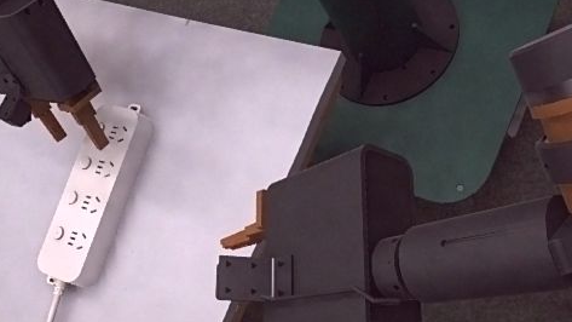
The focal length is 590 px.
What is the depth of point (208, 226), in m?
0.614
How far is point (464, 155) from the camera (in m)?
0.941
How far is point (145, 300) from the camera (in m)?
0.622
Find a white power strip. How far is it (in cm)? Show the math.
Position in the image: (94, 178)
Edge pixels: (58, 295), (130, 104)
Span in the image = sqrt((130 - 58)^2 + (295 - 104)^2) = 204 px
Physical span ≈ 22.6 cm
Depth = focal length * physical span / span in the image = 590 * 22.6 / 204 = 65.4 cm
